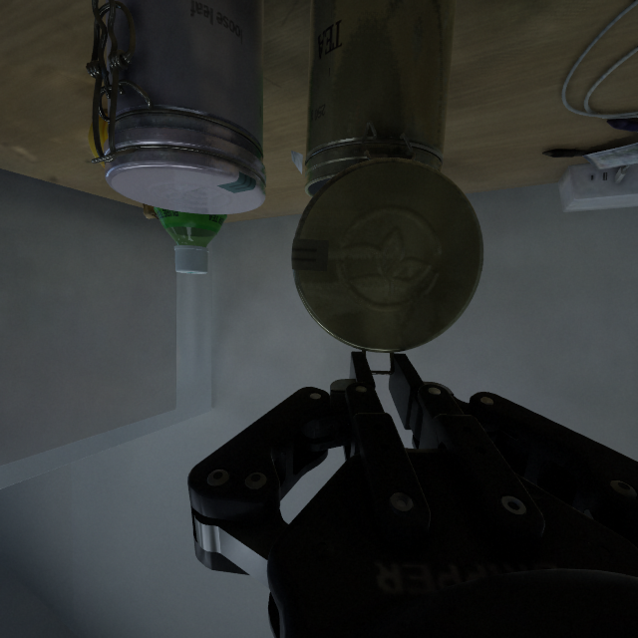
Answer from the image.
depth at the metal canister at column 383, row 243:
153mm
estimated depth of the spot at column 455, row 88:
354mm
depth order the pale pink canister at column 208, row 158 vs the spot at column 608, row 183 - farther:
The spot at column 608, row 183
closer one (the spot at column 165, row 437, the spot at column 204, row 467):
The spot at column 204, row 467
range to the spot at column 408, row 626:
40mm
